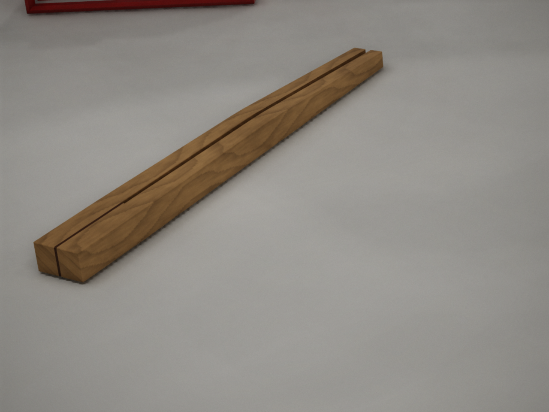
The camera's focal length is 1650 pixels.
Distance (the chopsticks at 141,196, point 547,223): 0.105 meters.
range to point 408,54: 0.526 meters.
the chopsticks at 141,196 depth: 0.429 meters.
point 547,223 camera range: 0.412 meters.
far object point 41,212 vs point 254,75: Point 254,75.
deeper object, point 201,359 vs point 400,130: Point 400,130.
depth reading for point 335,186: 0.444 meters.
